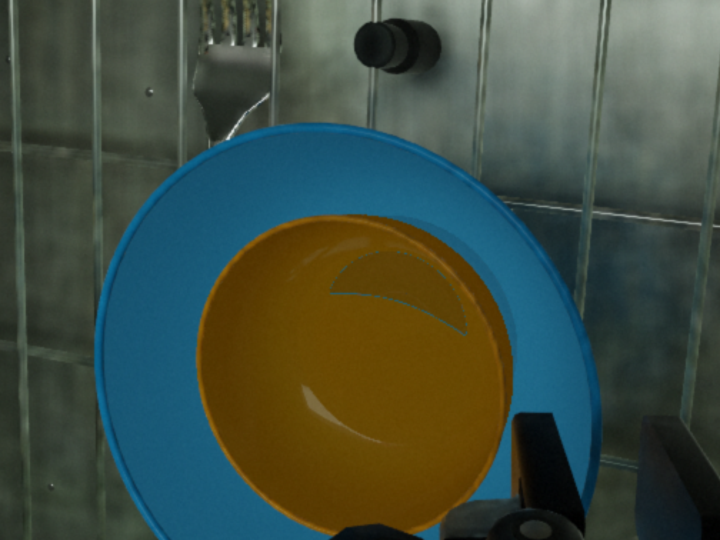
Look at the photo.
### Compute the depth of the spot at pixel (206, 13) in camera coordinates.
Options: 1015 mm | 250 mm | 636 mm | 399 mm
250 mm

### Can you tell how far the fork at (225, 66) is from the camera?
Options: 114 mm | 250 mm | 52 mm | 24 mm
250 mm

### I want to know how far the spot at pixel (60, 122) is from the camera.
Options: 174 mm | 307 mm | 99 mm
307 mm

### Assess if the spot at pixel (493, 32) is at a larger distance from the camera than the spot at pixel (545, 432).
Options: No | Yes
Yes

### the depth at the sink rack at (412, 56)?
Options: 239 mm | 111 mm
239 mm

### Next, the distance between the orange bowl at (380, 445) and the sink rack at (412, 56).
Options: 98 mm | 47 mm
98 mm

